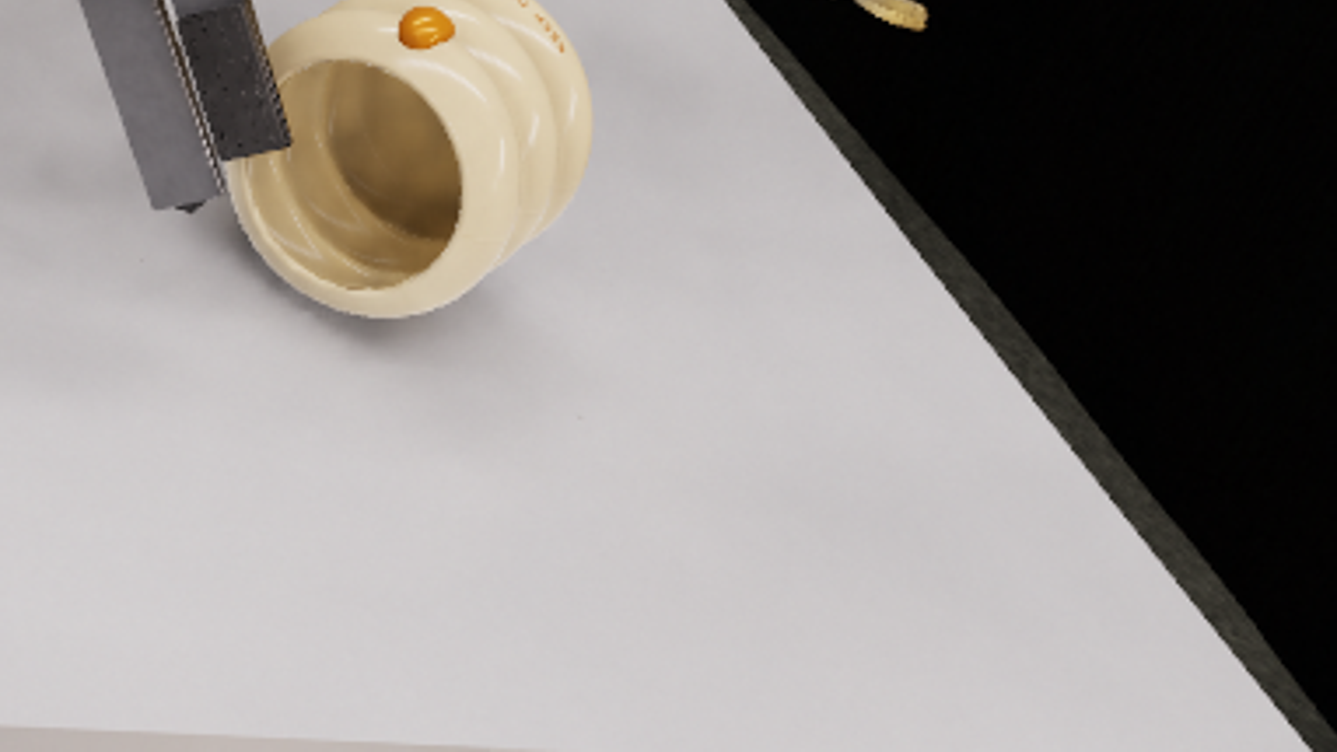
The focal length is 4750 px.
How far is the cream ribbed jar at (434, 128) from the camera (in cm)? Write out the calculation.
Physical size ≈ 12.8 cm
Opposite edges: (248, 234), (573, 50)
Size in the image = √((573 − 248)² + (234 − 50)²) = 373 px
Distance = focal length × physical size ÷ size in the image = 4750 × 12.8 ÷ 373 = 163.0 cm
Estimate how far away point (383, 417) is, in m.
1.554
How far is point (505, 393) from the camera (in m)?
1.606
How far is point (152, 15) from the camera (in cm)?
150.6
